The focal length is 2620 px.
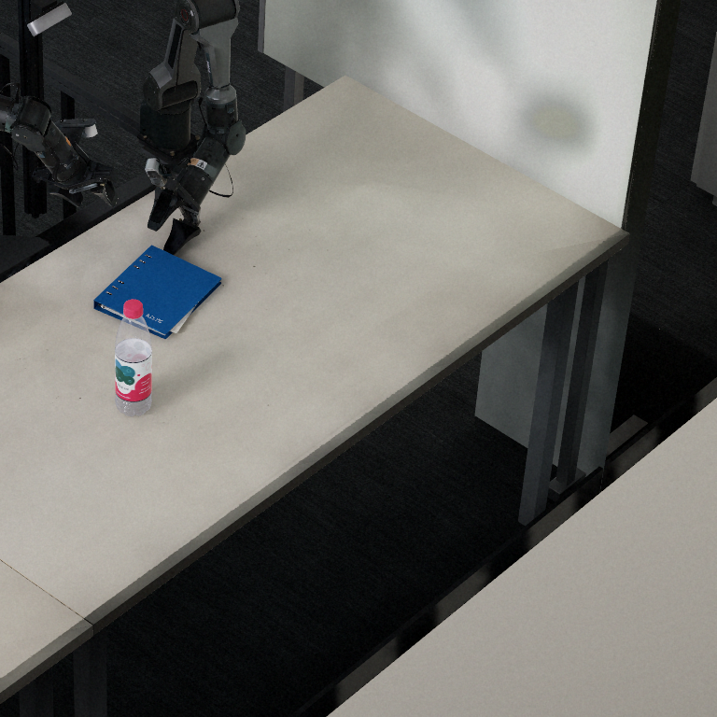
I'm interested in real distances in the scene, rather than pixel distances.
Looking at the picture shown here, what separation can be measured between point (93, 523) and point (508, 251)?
1039 millimetres

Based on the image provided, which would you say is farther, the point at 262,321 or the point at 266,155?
the point at 266,155

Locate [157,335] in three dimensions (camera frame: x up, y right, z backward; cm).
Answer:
(4.0, -35.6, -462.1)

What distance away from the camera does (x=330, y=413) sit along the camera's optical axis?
4.497 m

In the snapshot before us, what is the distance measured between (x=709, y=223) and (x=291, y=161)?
1505mm

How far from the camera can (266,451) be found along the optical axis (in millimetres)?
4415

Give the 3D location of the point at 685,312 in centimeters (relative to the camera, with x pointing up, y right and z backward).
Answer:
(10.5, 74.3, -593.7)

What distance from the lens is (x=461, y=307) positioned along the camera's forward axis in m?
4.731

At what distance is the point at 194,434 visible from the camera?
14.555 feet

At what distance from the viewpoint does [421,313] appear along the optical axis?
4.712 m

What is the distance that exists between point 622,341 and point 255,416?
1017mm

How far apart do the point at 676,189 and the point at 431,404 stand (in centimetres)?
101.3

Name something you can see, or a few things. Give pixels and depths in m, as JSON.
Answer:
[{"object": "water bottle", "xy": [131, 401], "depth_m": 4.431}, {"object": "blue binder", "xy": [180, 288], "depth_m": 4.702}]

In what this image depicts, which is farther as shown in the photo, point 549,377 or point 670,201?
point 670,201

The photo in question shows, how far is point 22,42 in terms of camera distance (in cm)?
462.3

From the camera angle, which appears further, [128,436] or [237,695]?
[237,695]

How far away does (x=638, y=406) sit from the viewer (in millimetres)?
5685

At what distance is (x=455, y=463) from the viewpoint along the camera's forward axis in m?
5.516
